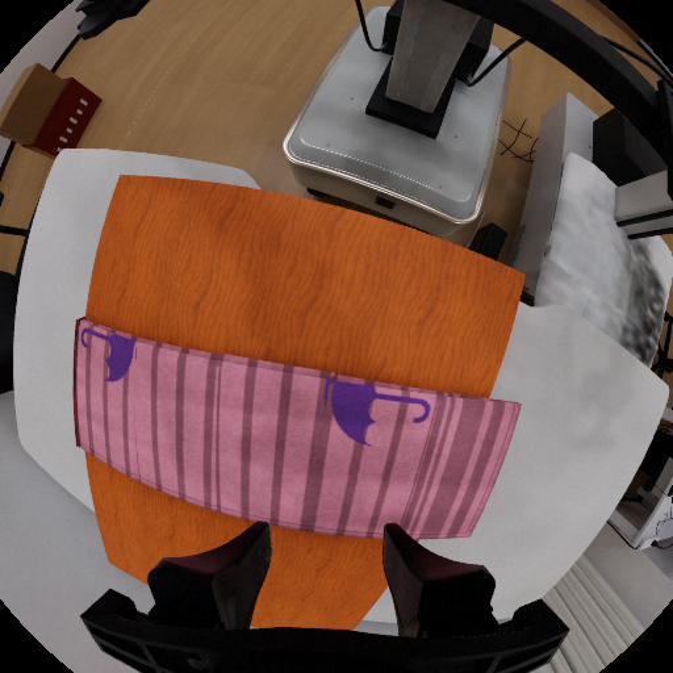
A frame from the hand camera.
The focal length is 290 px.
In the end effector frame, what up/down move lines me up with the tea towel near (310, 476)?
0.005 m up.
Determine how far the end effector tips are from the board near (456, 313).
0.168 m.
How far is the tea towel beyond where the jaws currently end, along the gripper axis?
0.082 m.
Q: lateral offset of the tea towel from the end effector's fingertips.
0.014 m left.
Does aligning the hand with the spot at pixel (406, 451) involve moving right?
Yes.
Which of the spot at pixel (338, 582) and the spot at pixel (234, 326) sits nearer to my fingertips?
The spot at pixel (234, 326).
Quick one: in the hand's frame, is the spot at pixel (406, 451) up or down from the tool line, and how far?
0.026 m up.
